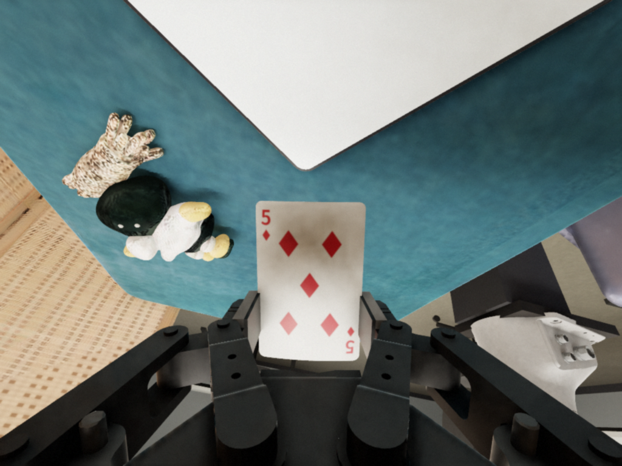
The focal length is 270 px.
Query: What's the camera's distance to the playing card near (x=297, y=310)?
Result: 14.4 cm
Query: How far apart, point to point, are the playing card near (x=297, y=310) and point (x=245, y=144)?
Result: 21.3 cm
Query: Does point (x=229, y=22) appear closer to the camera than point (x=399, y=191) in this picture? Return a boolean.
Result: True
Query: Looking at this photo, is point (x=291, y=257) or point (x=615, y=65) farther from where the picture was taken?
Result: Point (x=615, y=65)
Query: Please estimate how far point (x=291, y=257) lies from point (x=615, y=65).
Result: 26.5 cm
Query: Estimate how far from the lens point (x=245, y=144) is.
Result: 29.5 cm
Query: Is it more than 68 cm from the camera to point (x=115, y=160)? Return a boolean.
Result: False
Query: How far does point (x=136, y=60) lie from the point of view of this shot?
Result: 24.0 cm
